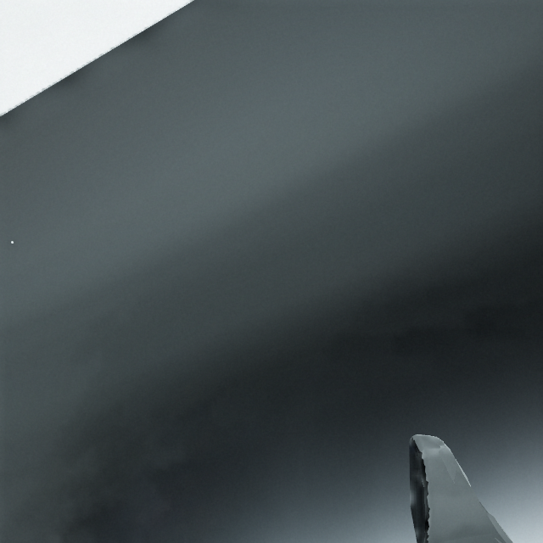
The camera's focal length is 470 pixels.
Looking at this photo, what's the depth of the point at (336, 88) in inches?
Roughly 7.9 inches.
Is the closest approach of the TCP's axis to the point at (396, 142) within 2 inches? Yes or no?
No.
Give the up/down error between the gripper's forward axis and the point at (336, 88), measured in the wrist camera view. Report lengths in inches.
4.1 inches up.
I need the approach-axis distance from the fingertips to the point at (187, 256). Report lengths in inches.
Roughly 4.3 inches.
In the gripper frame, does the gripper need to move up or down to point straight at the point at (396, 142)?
Up.
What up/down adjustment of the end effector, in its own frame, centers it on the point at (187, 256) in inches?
1.3 inches up.
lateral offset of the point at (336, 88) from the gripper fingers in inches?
1.1 inches left.
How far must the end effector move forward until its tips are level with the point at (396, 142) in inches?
Roughly 4.0 inches.
